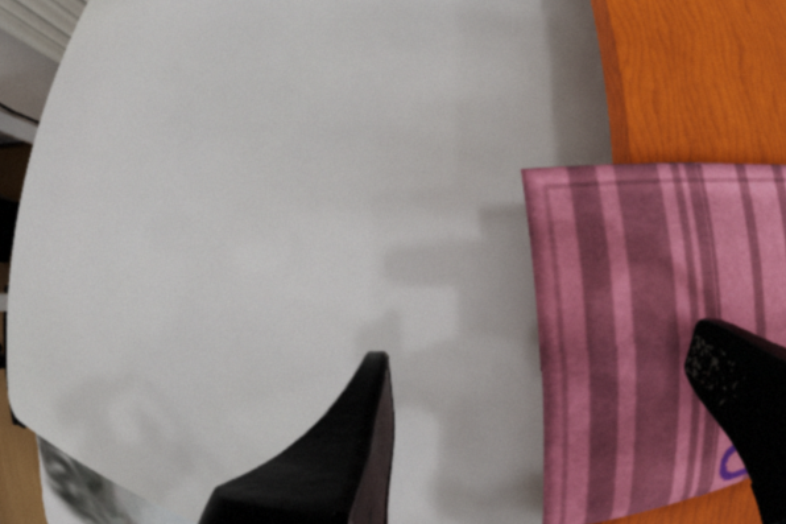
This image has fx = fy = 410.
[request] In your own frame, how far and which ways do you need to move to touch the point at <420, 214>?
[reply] left 37 mm; up 8 mm; forward 148 mm
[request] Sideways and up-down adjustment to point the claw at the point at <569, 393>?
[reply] right 11 mm; down 21 mm
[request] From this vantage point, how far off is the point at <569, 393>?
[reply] 131 mm
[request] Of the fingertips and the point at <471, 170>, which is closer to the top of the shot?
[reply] the point at <471, 170>
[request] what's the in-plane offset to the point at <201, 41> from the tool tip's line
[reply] left 220 mm; up 146 mm
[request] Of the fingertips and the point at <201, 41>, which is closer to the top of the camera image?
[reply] the point at <201, 41>
